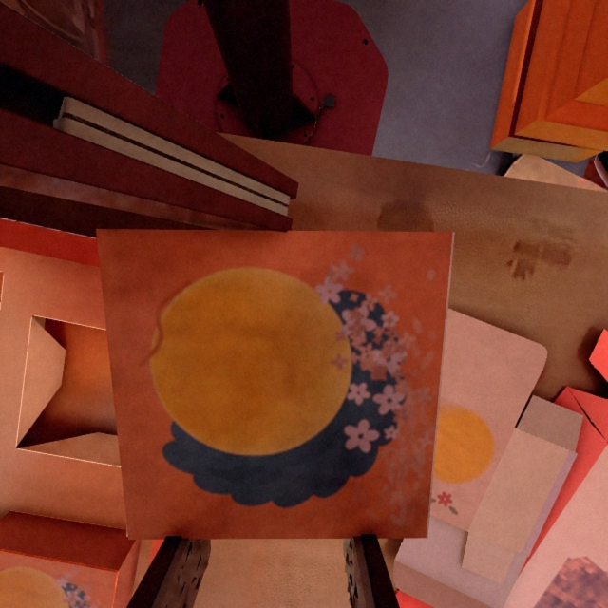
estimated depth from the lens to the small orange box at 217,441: 6.8 centimeters
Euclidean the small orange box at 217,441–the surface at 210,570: 23.2 centimeters
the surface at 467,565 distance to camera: 18.9 centimeters
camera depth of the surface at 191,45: 63.8 centimeters
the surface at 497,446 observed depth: 18.5 centimeters
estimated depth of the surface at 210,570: 20.8 centimeters
